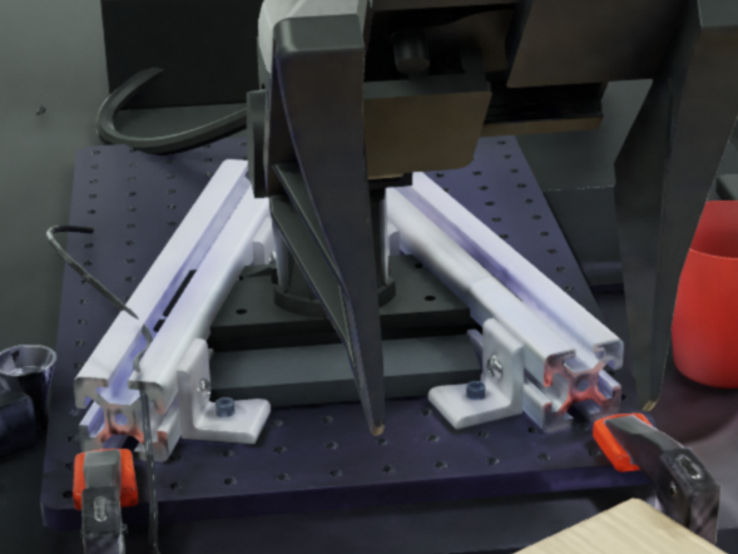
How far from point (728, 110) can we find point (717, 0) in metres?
0.03

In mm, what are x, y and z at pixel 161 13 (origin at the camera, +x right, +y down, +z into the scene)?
(-152, -193, 1292)

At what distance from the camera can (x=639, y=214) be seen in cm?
49.1

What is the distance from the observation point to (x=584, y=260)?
106.2cm

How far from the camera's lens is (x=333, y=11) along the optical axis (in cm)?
82.9

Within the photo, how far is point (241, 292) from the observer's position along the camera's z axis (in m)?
0.94

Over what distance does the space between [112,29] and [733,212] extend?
53.6 centimetres

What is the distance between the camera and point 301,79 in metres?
0.43

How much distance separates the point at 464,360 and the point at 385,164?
40.4cm

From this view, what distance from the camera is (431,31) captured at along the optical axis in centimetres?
47.1

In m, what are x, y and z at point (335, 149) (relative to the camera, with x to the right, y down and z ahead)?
(-0.009, -0.032, 0.445)

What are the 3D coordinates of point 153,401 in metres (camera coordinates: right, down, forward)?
(-0.103, 0.059, 0.838)

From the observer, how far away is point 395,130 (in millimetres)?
492

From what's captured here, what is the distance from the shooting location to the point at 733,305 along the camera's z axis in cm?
89.8

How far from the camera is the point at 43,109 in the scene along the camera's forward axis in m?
1.32
